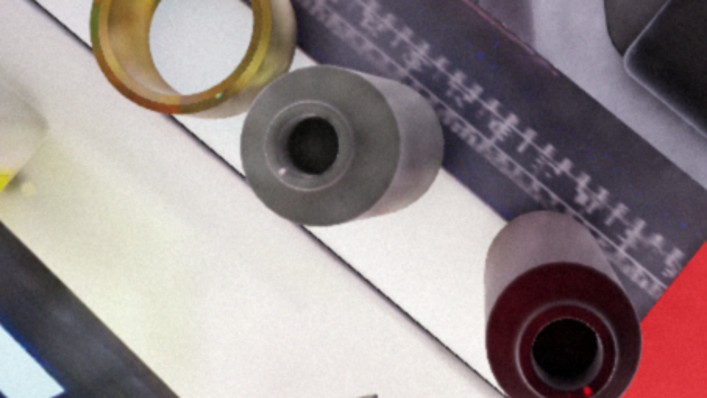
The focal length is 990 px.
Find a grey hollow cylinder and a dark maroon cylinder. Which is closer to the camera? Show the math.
Grey hollow cylinder: at (316, 150), depth: about 32.7 cm
Dark maroon cylinder: at (532, 283), depth: about 29.0 cm
Depths: 29.0 < 32.7
Closer to the camera: dark maroon cylinder
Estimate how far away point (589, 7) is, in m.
0.855
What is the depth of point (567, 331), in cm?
29.2
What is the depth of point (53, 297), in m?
0.303
